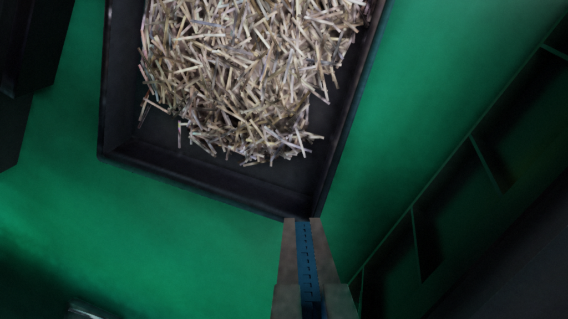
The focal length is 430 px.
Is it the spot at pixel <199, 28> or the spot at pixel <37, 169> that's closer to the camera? the spot at pixel <199, 28>
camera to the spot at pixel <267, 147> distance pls 336 mm
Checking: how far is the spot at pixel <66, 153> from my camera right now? 391 mm
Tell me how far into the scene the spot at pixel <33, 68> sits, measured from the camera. 327 mm
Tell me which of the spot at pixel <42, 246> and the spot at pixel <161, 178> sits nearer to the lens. the spot at pixel <161, 178>
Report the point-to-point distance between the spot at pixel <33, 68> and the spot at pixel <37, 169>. 118 mm
